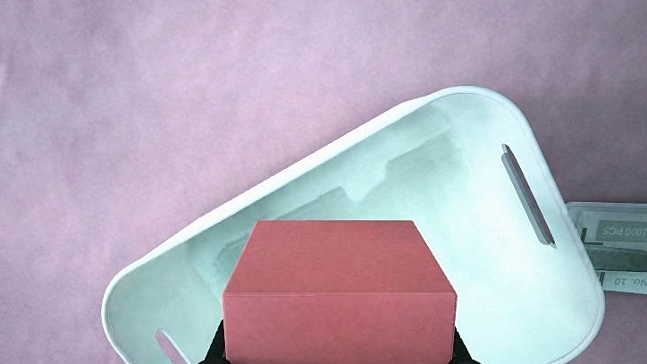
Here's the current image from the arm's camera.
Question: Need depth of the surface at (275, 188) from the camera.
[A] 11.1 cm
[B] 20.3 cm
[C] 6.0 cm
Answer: B

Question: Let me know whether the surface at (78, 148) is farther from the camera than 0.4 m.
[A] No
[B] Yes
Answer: A

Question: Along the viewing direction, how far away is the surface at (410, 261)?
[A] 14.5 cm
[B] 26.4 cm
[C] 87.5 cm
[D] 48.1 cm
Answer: A

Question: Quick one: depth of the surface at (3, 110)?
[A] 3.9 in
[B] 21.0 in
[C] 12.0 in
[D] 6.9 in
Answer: C

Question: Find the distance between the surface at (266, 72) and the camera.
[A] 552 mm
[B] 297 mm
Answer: B

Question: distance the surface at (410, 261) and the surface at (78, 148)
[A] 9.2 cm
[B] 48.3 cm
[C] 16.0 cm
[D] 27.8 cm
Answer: D

